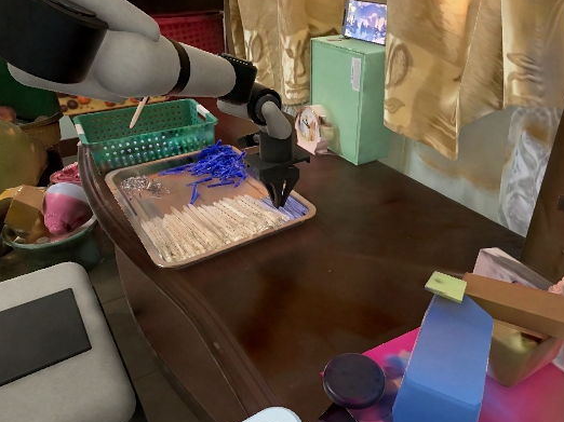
what is distance of the shallow rectangular tray at [177, 194] to the camera
Give it in centimetres.
89.6cm

what is distance of the point at [139, 303] to the camera
Give it in centimetres.
109.9cm

what is distance of the point at [193, 201] to the camera
Give it in centimetres.
86.5cm

what is distance of the point at [511, 343] to the camera
Give it in centimetres.
36.7cm

what is distance of the point at [405, 18] to the camera
Give it in centimetres.
77.2cm

